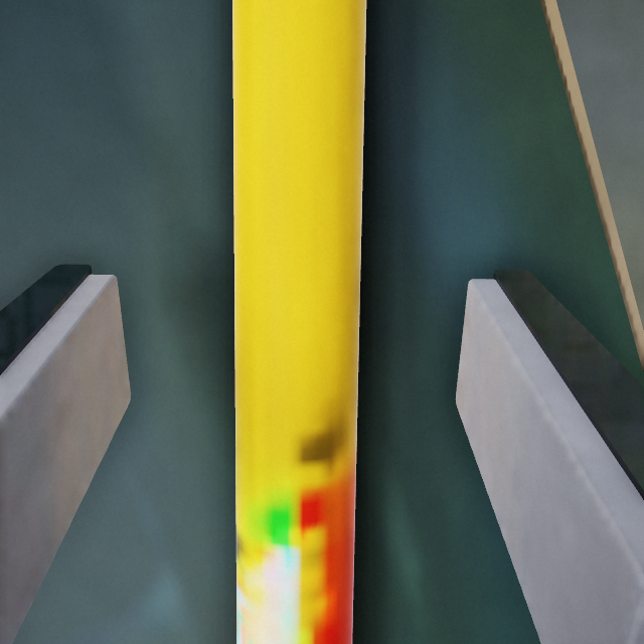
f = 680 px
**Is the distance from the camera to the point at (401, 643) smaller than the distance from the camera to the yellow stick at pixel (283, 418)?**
No

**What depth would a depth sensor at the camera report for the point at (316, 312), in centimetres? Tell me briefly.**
Looking through the camera, the point at (316, 312) is about 8.5cm away.

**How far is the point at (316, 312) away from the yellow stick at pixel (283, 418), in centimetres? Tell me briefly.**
The Euclidean distance from the point at (316, 312) to the yellow stick at pixel (283, 418) measures 1.4cm.

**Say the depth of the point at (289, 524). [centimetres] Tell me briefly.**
The range from the camera to the point at (289, 524) is 8.9cm.

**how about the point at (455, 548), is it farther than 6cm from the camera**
Yes

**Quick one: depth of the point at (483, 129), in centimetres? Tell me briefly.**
Looking through the camera, the point at (483, 129) is about 9.8cm away.

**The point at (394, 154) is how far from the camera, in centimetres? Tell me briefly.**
The range from the camera to the point at (394, 154) is 9.9cm.

